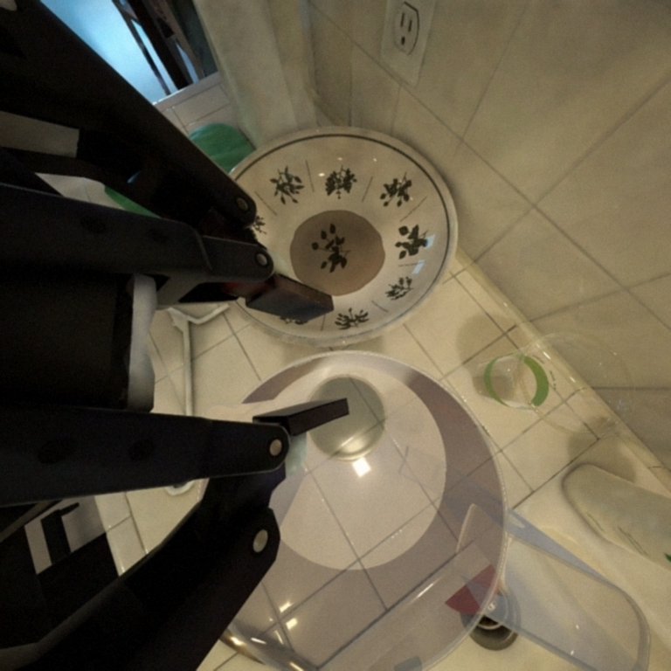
### Less than 600 millimeters from the camera: is that where the surface at <281, 111> is?
Yes.

### Need depth of the surface at <508, 230> from the camera. I need it in mm. Digits only.
252

### Seen from the camera, which is farther off, the clear cup at <551, 386> or the surface at <574, 134>?
clear cup at <551, 386>

### Which is closest to the camera between the surface at <117, 509> and the surface at <308, 314>?
surface at <308, 314>

